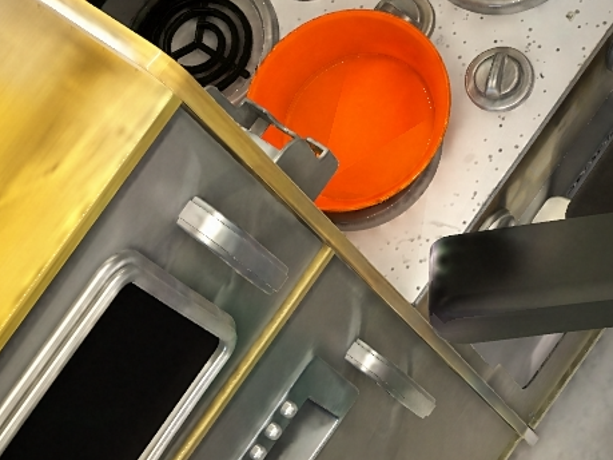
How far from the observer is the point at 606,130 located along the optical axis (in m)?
1.277

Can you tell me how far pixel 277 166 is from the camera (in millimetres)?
834

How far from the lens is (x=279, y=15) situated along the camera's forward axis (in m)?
1.226

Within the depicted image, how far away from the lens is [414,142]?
1132mm

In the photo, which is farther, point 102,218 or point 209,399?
point 209,399

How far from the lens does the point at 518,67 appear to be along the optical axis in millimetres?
1138

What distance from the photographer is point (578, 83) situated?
3.794ft

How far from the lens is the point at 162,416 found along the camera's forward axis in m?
0.892

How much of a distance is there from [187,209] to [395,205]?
36.9cm

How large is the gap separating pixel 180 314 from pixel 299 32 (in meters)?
0.366

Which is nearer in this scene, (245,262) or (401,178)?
(245,262)

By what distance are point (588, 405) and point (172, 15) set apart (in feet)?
2.201

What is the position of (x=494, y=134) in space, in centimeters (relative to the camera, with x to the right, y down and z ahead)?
(14.1, -7.2, 113.8)

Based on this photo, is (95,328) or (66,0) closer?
(66,0)

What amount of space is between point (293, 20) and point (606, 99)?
263mm

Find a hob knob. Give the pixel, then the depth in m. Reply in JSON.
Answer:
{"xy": [494, 74], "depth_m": 1.130}

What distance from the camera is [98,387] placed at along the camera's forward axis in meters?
0.812

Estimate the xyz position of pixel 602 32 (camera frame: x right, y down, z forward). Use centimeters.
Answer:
(22.2, -14.7, 113.6)
